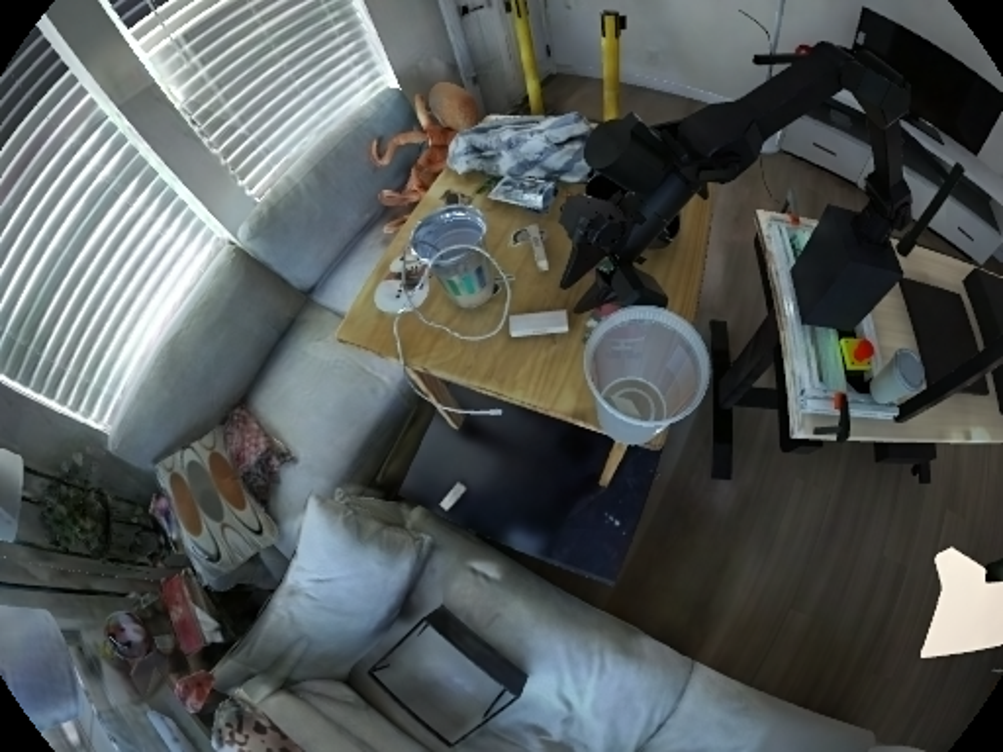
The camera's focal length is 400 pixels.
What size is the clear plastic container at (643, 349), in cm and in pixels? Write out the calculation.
Physical size ≈ 12.0 cm
Edge pixels: (630, 305), (664, 428)
Size in pixels = sqrt((664 - 630)^2 + (428 - 305)^2) = 128 px
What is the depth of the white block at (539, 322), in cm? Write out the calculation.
Physical size ≈ 7.6 cm
Edge pixels: (509, 326), (567, 320)
Size in pixels = sqrt((567 - 509)^2 + (326 - 320)^2) = 58 px
Distance from the camera = focal length * physical size / size in pixels = 400 * 7.6 / 58 = 52.4 cm
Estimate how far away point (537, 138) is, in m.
0.58
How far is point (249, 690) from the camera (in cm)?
72.7
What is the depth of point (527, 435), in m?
1.03
